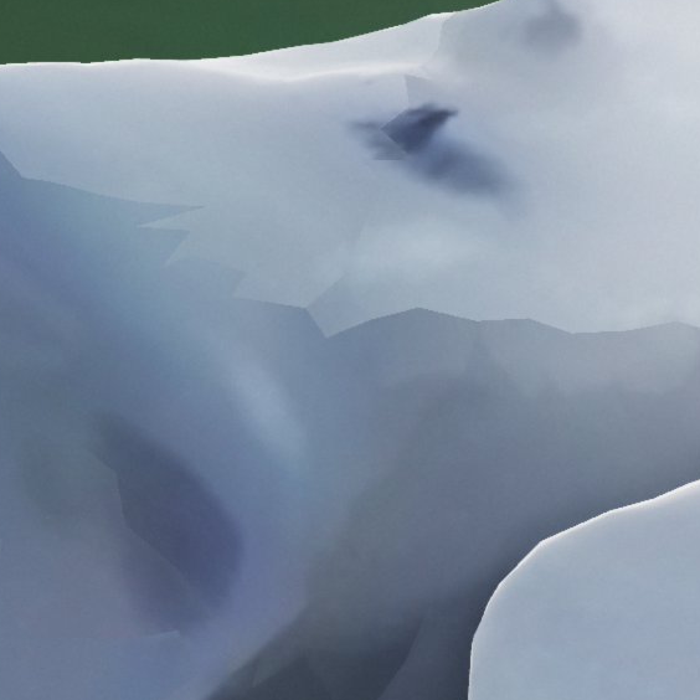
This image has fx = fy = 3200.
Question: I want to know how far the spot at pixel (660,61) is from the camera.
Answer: 75.8 centimeters

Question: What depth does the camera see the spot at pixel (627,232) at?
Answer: 71.9 centimeters

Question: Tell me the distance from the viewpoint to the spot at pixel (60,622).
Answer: 73.8 centimeters

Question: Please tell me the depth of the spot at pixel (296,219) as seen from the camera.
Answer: 71.9 centimeters

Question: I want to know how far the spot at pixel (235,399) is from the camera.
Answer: 71.8 centimeters

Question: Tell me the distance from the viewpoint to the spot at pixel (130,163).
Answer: 72.7 centimeters

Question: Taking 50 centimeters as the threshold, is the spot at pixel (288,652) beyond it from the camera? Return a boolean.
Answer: true

